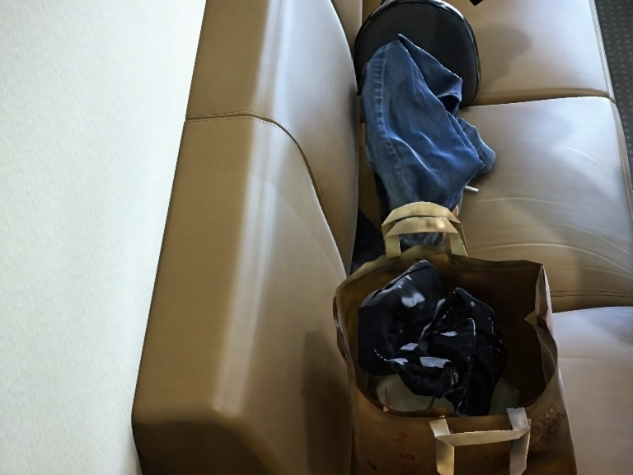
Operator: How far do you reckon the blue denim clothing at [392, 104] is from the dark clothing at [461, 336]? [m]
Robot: 0.73 m
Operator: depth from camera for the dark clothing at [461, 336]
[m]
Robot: 1.77 m
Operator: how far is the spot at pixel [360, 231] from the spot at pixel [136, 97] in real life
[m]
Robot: 0.82 m
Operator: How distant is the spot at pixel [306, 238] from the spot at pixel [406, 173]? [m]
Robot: 0.40 m
